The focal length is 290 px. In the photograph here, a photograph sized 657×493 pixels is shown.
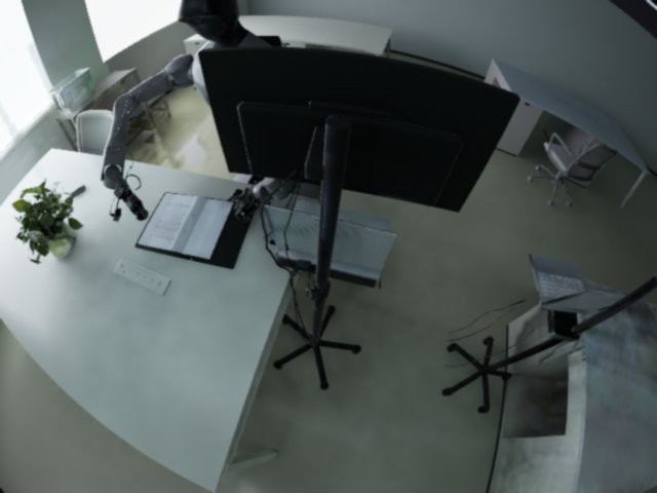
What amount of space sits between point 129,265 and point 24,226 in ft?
2.095

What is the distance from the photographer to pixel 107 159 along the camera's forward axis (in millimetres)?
943

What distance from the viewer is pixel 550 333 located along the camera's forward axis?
862mm

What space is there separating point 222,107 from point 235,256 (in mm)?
641

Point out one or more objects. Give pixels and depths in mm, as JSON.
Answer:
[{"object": "black folder", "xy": [199, 220], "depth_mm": 1180}, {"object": "green potted plant", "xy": [52, 236], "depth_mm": 875}, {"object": "white power strip", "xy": [154, 282], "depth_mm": 1007}]

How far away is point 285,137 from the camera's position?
1.971 ft

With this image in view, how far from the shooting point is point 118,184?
1003 mm

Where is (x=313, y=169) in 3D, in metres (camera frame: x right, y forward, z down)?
(-0.026, 0.503, -0.135)

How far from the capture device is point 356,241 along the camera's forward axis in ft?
2.646

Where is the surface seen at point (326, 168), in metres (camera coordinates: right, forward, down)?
(-0.003, 0.491, -0.133)

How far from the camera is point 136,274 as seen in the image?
3.337 ft

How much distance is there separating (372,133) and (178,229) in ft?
3.117

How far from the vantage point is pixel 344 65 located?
0.458m

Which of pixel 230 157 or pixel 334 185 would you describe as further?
pixel 230 157

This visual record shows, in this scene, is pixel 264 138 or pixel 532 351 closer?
pixel 264 138

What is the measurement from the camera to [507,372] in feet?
4.905

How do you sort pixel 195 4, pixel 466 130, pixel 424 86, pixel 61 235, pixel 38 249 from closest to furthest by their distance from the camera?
pixel 424 86, pixel 466 130, pixel 195 4, pixel 38 249, pixel 61 235

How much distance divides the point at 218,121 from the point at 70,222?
41.60 inches
